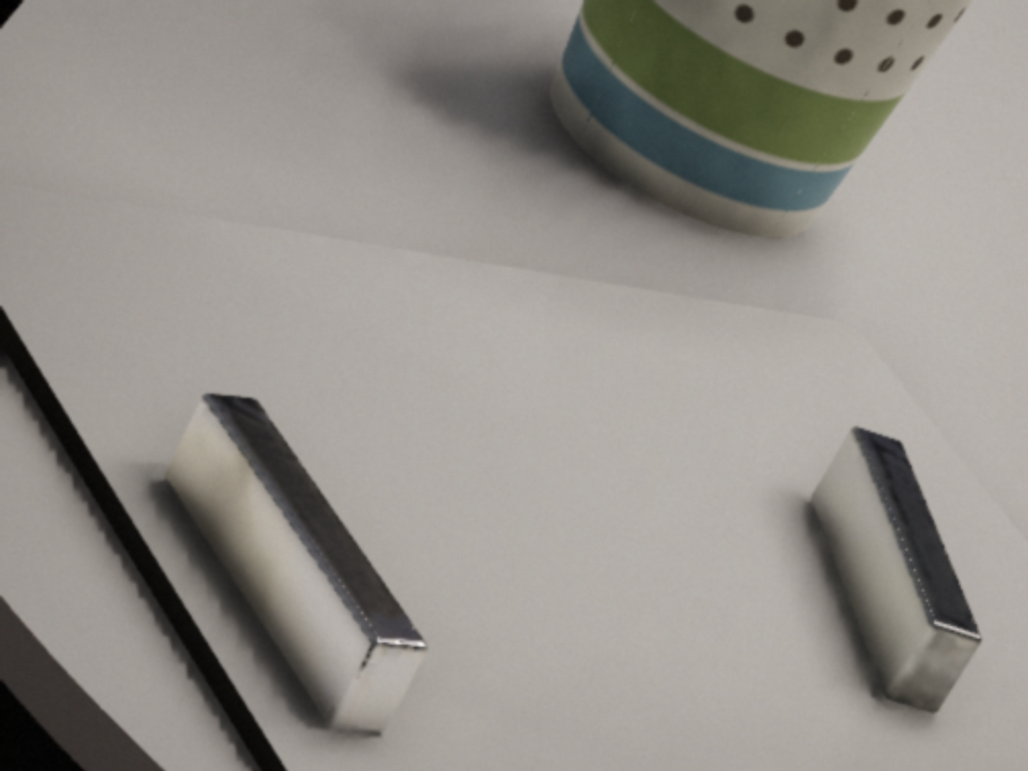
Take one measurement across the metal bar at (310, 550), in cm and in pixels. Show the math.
Physical size: about 1.9 cm
Edge pixels: (244, 595), (346, 527)
Apparent size = sqrt((346 - 244)^2 + (595 - 527)^2) = 123 px
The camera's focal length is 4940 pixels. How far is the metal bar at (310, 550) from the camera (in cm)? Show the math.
Distance from the camera = focal length * physical size / apparent size = 4940 * 1.9 / 123 = 76.3 cm
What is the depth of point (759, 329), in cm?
91.2
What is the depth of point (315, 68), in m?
0.929
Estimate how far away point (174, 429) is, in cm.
77.9
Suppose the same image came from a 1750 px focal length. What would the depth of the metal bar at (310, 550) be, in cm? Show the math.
Distance from the camera = focal length * physical size / apparent size = 1750 * 1.9 / 123 = 27.0 cm
